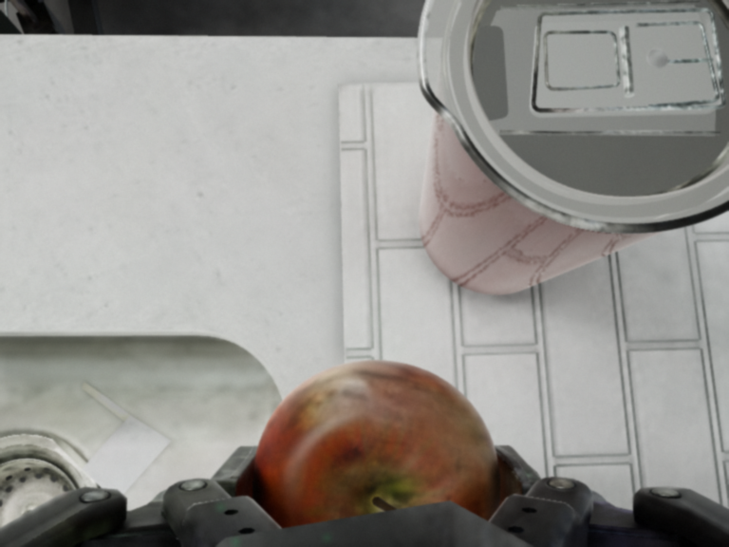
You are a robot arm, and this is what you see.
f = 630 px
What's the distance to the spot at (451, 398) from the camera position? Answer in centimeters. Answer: approx. 15.6 centimetres
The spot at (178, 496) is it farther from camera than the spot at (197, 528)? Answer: yes
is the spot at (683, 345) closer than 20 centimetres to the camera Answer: no
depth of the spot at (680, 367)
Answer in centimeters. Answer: approx. 28.4 centimetres
